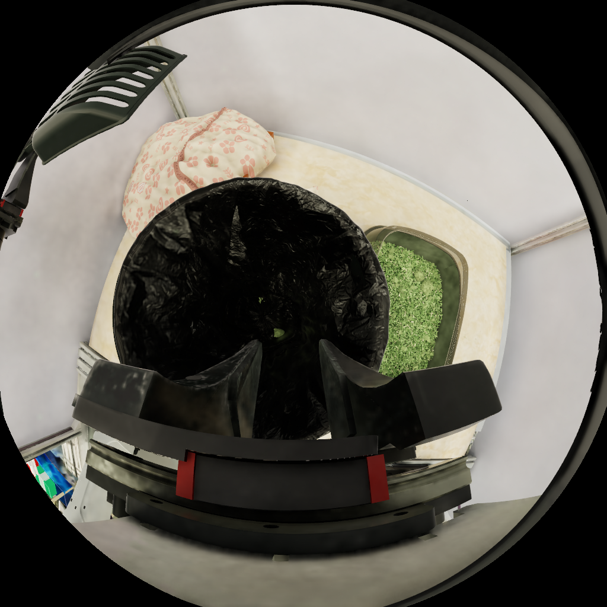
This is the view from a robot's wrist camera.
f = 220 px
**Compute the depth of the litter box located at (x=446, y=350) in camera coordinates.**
Around 39.9 cm.

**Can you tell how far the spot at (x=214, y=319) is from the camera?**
Around 34.4 cm.

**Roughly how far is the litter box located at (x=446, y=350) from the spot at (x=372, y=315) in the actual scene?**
Around 34.9 cm.

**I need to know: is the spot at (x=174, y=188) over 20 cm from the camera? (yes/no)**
Yes.

